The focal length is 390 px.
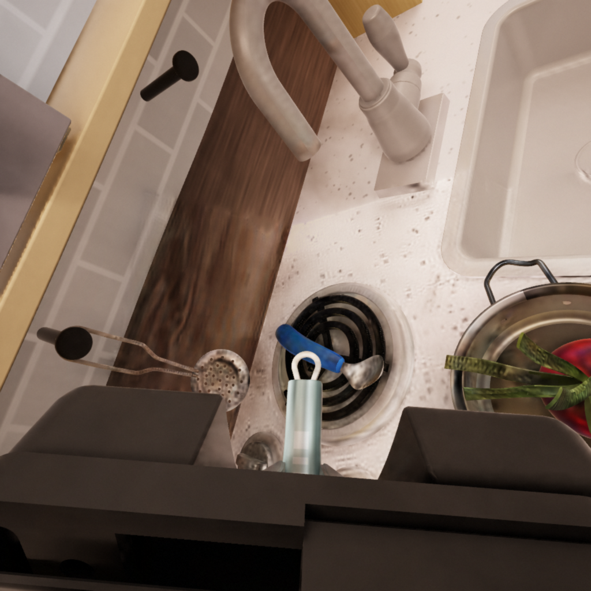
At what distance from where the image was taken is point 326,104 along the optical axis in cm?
46.7

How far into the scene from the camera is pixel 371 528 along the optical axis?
0.033 metres

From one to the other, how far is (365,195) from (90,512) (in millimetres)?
368

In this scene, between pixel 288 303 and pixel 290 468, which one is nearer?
pixel 290 468

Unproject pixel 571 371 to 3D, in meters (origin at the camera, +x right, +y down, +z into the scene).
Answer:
(0.119, 0.033, 0.167)

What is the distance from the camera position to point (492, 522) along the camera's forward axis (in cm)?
3.3

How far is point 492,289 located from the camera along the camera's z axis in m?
0.263

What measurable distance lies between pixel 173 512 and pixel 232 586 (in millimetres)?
14

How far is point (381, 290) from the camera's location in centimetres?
32.1

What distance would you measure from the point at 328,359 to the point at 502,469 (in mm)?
256

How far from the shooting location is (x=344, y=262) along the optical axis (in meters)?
0.359

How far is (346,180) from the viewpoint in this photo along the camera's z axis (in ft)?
1.301

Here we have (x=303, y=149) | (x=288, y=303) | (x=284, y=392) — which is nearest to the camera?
(x=303, y=149)

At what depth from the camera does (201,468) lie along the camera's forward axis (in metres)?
0.036

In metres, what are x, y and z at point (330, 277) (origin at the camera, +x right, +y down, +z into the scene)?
(0.033, -0.017, 0.363)

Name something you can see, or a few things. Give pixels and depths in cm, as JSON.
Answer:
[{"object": "metal strainer", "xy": [243, 367], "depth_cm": 30.5}, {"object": "blue handled utensil", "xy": [292, 337], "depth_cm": 32.1}, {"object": "tap spout", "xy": [249, 32], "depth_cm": 20.4}, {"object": "tap lever", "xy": [392, 48], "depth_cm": 30.8}]

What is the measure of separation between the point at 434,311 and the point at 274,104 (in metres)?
0.178

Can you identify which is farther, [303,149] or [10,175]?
[303,149]
